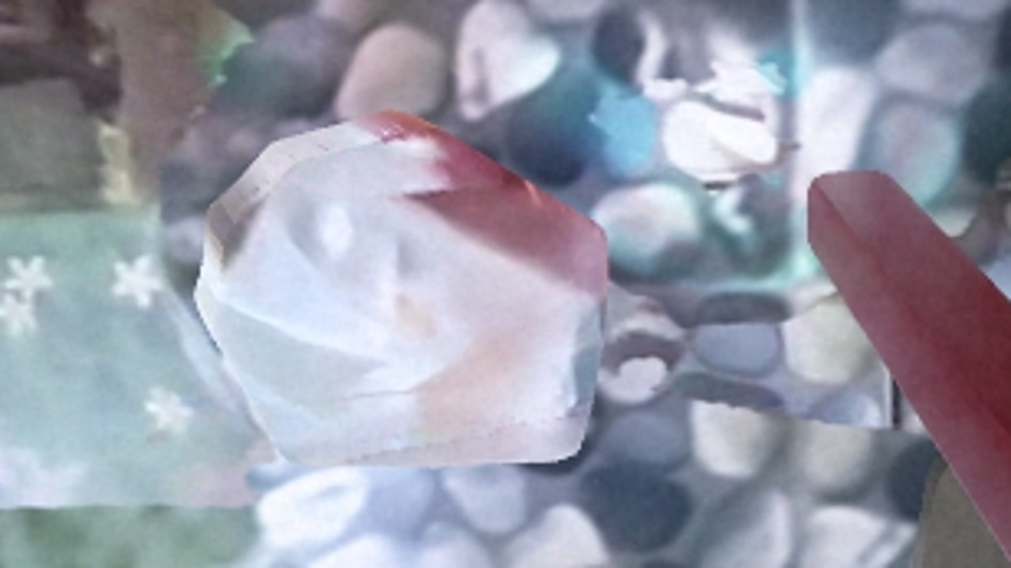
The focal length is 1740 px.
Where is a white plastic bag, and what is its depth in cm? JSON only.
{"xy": [343, 339], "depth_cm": 63.1}
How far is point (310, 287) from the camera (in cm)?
62.6
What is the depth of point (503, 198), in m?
0.63
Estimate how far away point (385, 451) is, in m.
0.67
